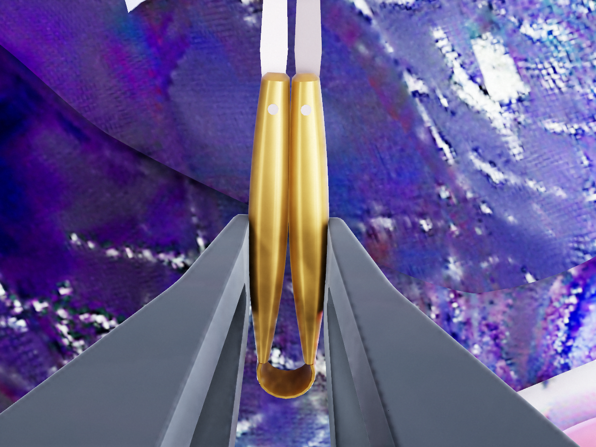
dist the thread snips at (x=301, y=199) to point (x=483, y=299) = 10 cm.
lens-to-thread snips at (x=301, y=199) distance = 11 cm.
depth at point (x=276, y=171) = 10 cm.
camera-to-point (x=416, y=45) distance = 15 cm.
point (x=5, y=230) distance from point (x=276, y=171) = 12 cm.
